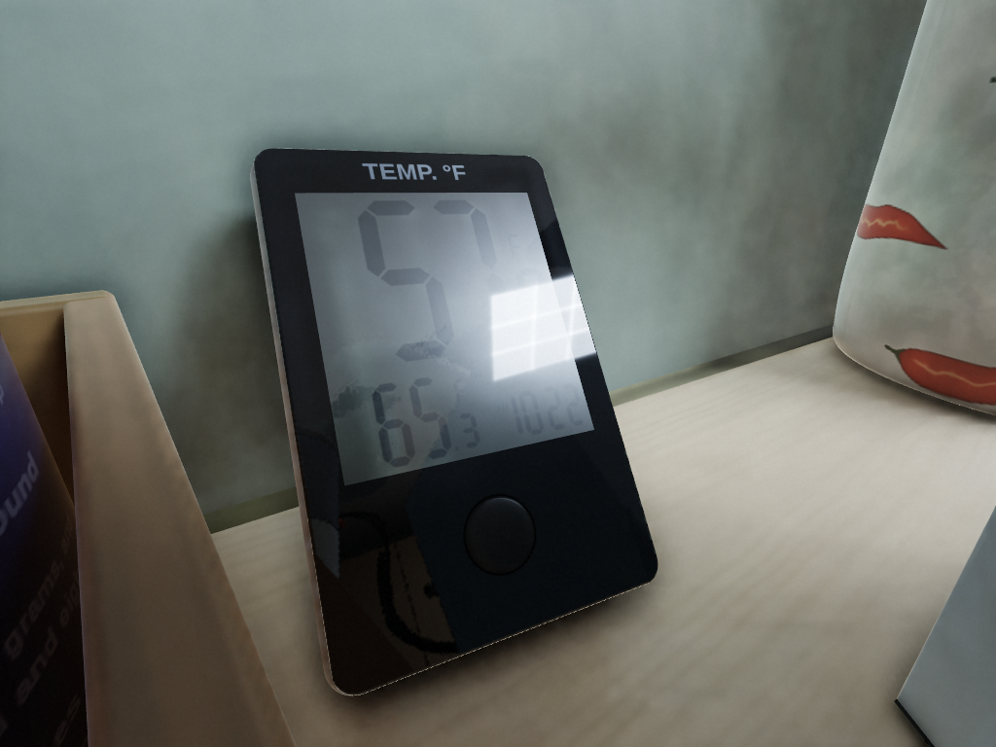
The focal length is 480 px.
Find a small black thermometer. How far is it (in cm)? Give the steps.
Location: (406, 273)
Edge pixels: (421, 152), (494, 642)
Size in pixels = √((494 − 421)² + (642 − 152)²) = 495 px
Real size ≈ 9.0 cm
Distance = focal length × real size ÷ size in pixels = 480 × 9.0 ÷ 495 = 8.7 cm
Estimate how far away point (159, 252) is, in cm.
9.4
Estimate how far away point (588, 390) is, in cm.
9.5
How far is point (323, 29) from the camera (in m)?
0.096
